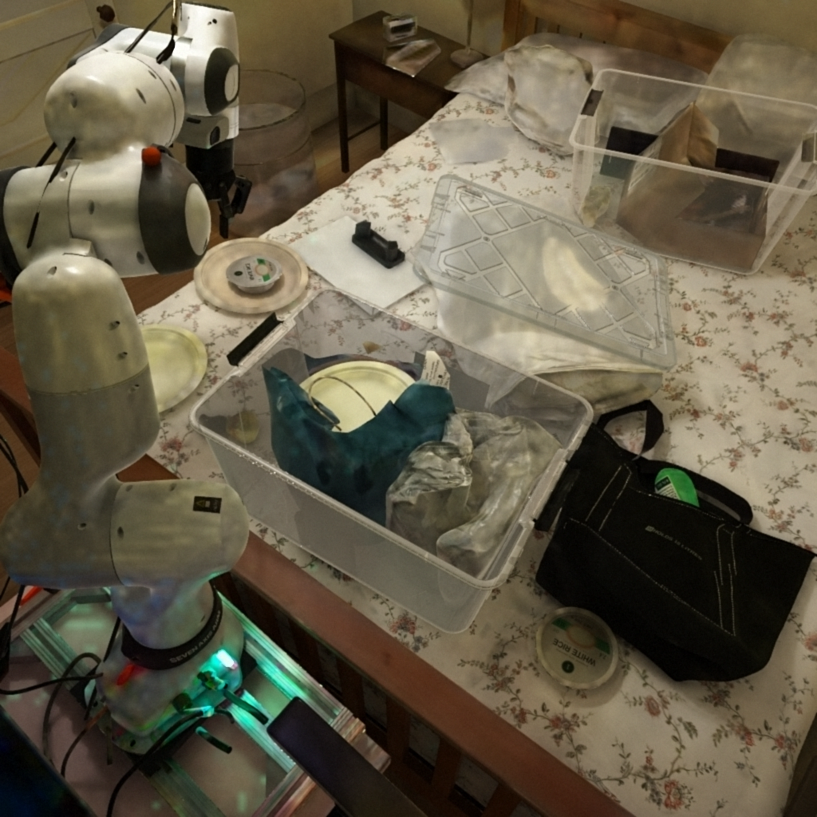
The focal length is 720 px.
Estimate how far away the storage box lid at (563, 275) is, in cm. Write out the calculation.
Physical size ~ 53.8 cm
Opposite edges: (426, 224), (670, 316)
Size in the image = sqrt((670 - 426)**2 + (316 - 224)**2) = 261 px
Distance = focal length * physical size / size in the image = 720 * 53.8 / 261 = 148.4 cm
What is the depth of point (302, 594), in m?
1.064
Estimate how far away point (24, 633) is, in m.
1.053
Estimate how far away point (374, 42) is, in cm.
280.7
